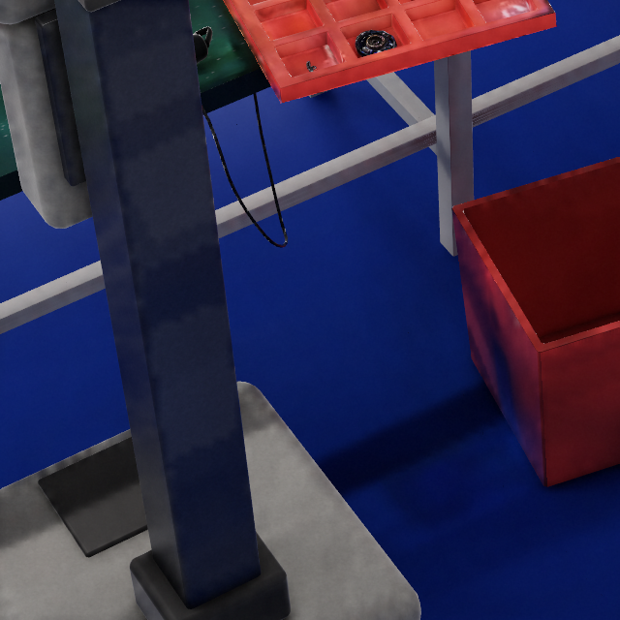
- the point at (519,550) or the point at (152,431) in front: The point at (152,431).
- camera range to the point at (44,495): 3.20 m.
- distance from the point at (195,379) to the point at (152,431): 0.09 m.
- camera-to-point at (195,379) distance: 2.68 m.
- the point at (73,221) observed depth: 2.63 m.
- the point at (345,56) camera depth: 2.88 m.
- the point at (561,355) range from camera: 3.20 m.
